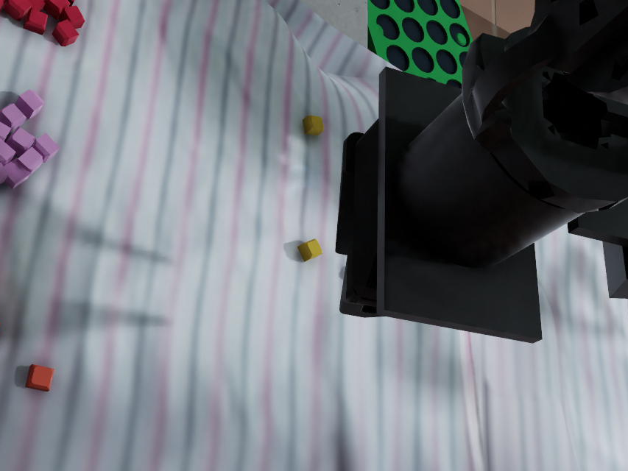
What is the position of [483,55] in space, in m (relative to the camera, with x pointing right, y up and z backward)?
(0.050, 0.053, -0.228)

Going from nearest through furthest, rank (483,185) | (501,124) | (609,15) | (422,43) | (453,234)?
(609,15), (501,124), (483,185), (453,234), (422,43)

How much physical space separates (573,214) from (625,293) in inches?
3.77

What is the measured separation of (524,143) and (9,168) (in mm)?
247

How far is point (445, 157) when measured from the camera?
0.840 feet

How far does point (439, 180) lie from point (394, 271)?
3.6 cm

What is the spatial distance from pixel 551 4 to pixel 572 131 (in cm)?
9.3

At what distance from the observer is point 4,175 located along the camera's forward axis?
35.8 centimetres

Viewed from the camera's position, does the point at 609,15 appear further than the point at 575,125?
No

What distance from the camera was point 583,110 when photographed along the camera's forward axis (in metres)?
0.253

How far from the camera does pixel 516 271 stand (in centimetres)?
29.3

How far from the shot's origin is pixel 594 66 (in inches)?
7.60

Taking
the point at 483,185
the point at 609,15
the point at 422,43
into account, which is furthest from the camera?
the point at 422,43

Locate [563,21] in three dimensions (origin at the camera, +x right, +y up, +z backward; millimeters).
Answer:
(61, 53, -191)

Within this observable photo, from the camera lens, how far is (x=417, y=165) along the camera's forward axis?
0.272 m

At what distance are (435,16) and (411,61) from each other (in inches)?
4.54

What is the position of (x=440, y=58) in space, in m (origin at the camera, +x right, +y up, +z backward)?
(0.186, 0.260, -1.140)

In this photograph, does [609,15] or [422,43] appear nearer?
[609,15]

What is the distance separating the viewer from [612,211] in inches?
11.97

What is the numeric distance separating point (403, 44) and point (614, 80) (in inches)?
37.04

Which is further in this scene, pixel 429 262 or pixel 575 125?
pixel 429 262

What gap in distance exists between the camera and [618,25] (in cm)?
18.0

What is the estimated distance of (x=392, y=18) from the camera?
3.613 ft
